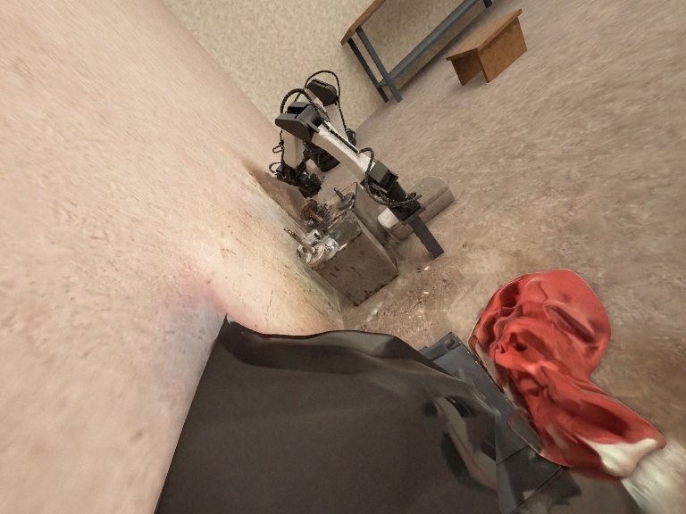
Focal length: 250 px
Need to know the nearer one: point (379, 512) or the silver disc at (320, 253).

point (379, 512)

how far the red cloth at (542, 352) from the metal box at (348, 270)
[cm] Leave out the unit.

61

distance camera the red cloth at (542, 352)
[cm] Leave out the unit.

50

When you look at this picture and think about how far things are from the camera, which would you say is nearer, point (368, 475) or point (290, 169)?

point (368, 475)

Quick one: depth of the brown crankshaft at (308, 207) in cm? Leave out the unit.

105

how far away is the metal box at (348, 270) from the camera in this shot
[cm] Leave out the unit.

97

